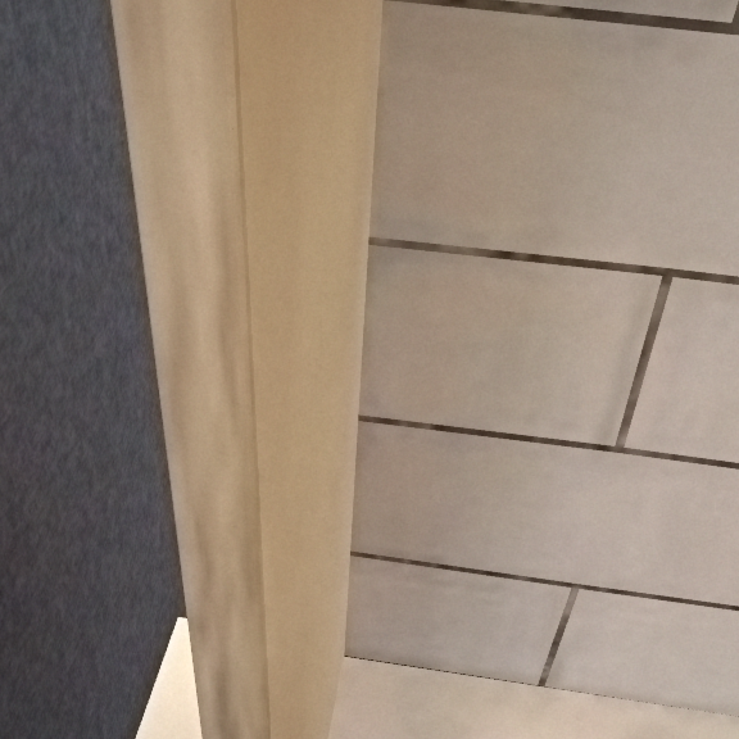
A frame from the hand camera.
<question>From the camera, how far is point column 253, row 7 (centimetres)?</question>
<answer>7.8 cm.</answer>
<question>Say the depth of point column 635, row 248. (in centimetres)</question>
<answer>Estimated at 16.0 cm.</answer>
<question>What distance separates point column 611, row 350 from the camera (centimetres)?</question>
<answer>Looks like 17.2 cm.</answer>
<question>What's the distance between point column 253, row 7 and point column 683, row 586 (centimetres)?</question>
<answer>It's about 16.1 cm.</answer>
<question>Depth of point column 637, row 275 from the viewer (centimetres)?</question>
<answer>I'd estimate 16.3 cm.</answer>
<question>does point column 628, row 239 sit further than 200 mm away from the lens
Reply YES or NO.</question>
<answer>NO</answer>
